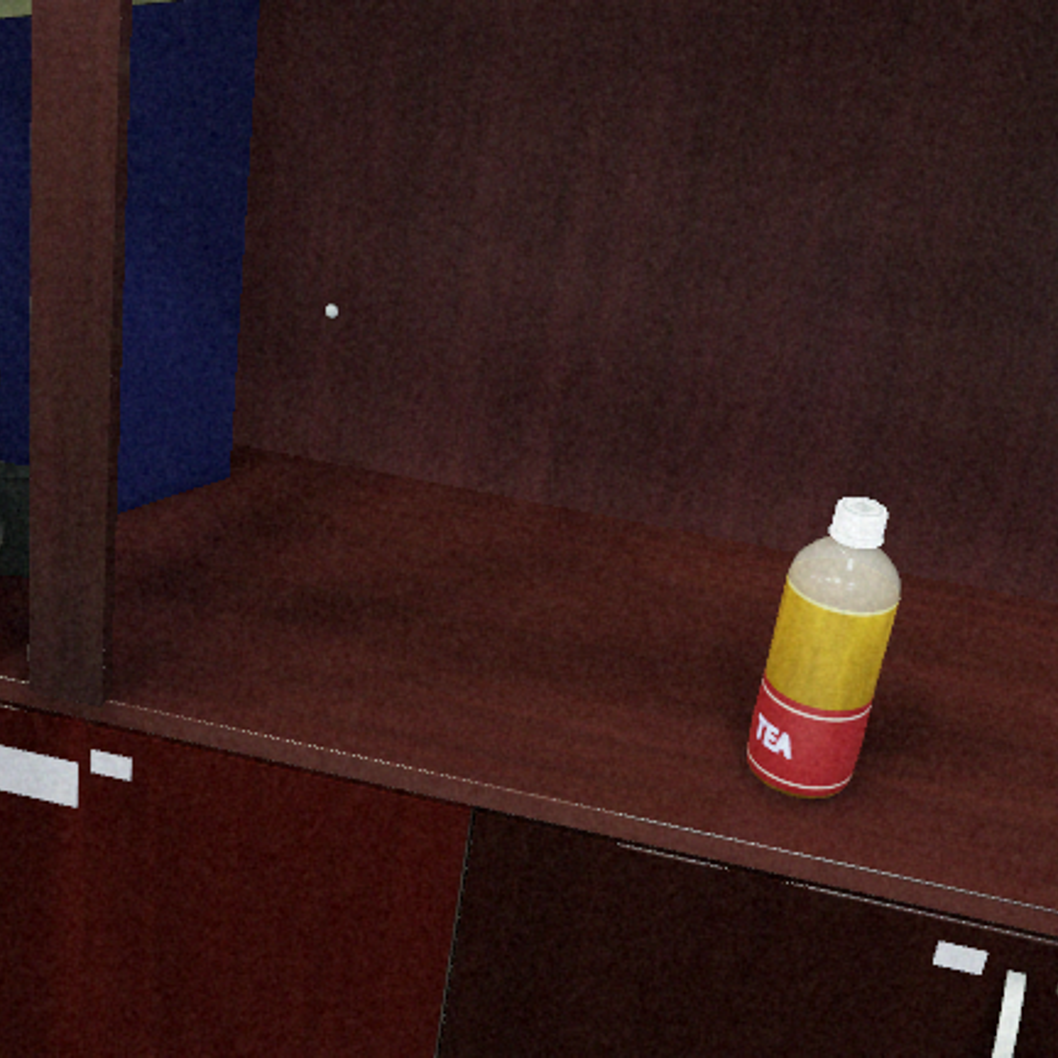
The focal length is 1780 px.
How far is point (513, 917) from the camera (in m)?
1.112
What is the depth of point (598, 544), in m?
1.361
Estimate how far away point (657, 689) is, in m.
1.187
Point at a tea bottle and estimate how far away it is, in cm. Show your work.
Position in the image: (806, 686)
Edge pixels: (769, 655), (876, 682)
Size in the image = √((876 - 769)² + (682 - 655)²) = 110 px
Physical size ≈ 6.4 cm
Distance from the camera = focal length × physical size / size in the image = 1780 × 6.4 / 110 = 103.6 cm
